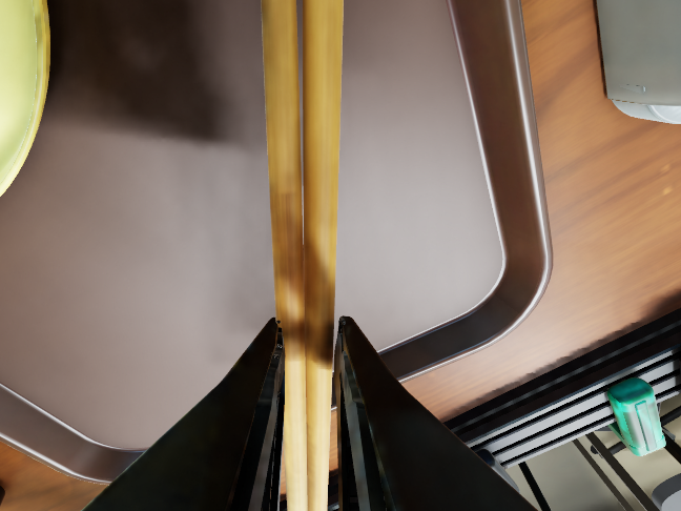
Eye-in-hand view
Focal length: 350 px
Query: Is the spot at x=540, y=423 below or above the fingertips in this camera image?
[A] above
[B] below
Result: [B]
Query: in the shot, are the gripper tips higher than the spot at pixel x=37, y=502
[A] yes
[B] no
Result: [A]
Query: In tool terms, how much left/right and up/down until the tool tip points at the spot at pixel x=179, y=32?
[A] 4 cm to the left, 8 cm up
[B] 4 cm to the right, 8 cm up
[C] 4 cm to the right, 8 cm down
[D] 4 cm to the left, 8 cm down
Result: [A]
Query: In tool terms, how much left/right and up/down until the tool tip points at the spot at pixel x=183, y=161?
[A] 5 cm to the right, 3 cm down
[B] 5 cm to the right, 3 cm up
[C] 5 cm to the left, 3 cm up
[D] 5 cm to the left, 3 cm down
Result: [C]
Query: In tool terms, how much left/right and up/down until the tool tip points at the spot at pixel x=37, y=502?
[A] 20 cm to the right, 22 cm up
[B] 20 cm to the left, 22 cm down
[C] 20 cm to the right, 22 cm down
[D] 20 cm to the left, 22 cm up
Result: [B]
